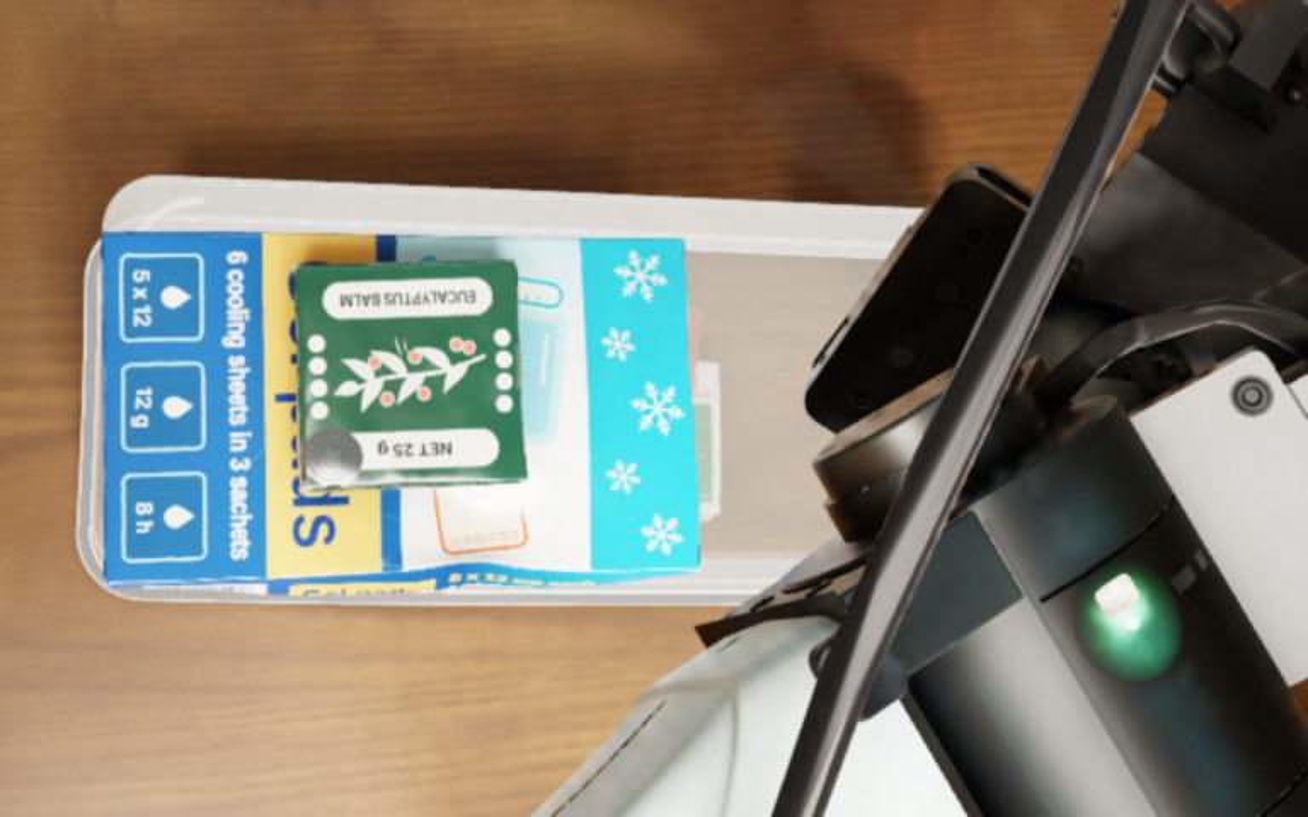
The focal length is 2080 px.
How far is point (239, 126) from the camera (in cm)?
72.5
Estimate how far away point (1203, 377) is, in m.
0.333
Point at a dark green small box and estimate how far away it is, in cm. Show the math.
Position in the image: (380, 407)
Opposite edges: (403, 262), (413, 488)
Span in pixels = √((413 − 403)² + (488 − 262)²) = 226 px
Real span ≈ 6.2 cm
Distance from the camera = focal length × real span ÷ span in pixels = 2080 × 6.2 ÷ 226 = 57.1 cm
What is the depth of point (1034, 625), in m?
0.284
